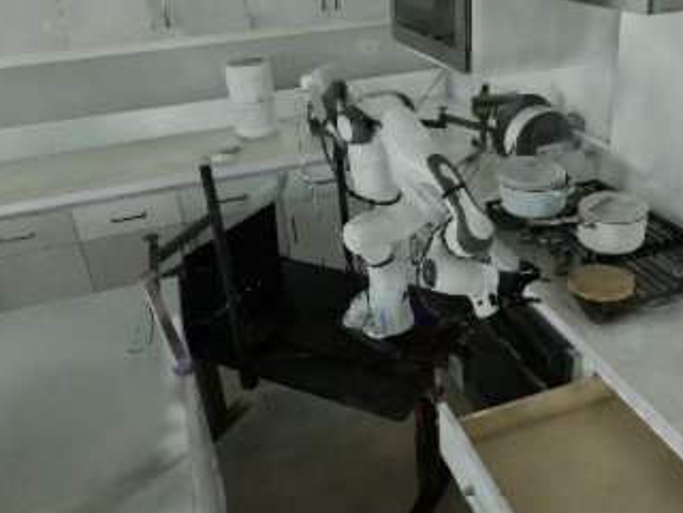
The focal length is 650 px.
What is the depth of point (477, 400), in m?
2.525
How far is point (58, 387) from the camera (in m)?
1.587
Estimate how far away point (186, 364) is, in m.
1.059
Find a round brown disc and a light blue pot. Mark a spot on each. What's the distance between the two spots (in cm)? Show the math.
Round brown disc: pixel (620, 283), depth: about 176.4 cm
Light blue pot: pixel (528, 204), depth: about 214.3 cm
Gap across the image: about 29.1 cm
Depth gap = 214.3 - 176.4 = 37.9 cm
Straight-line distance = sqrt(gap across the image^2 + depth gap^2) = sqrt(29.1^2 + 37.9^2) = 47.8 cm
